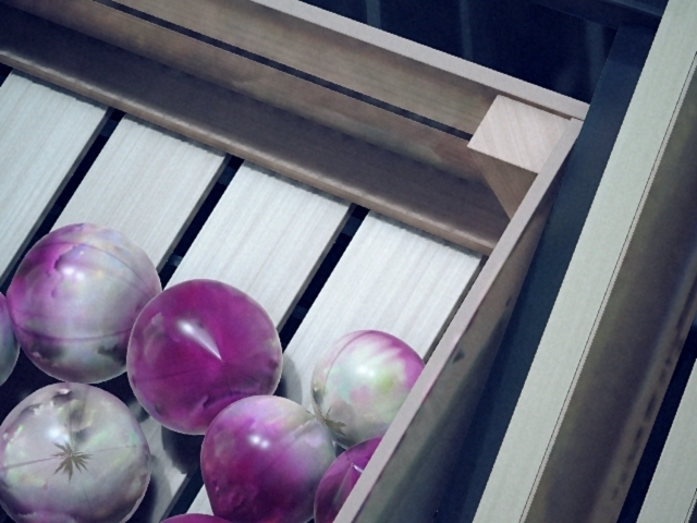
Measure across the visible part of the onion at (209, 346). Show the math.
True size: about 6.7 cm
Edges: (133, 392), (267, 313)
Size in pixels = sqrt((267 - 133)^2 + (392 - 313)^2) = 156 px
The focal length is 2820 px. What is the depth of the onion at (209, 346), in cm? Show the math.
Depth = focal length * true size / size in pixels = 2820 * 6.7 / 156 = 121.1 cm
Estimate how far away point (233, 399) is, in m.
1.21
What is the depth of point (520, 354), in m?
1.11
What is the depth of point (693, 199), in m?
1.10
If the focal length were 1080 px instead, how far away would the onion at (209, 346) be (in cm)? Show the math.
Depth = focal length * true size / size in pixels = 1080 * 6.7 / 156 = 46.4 cm
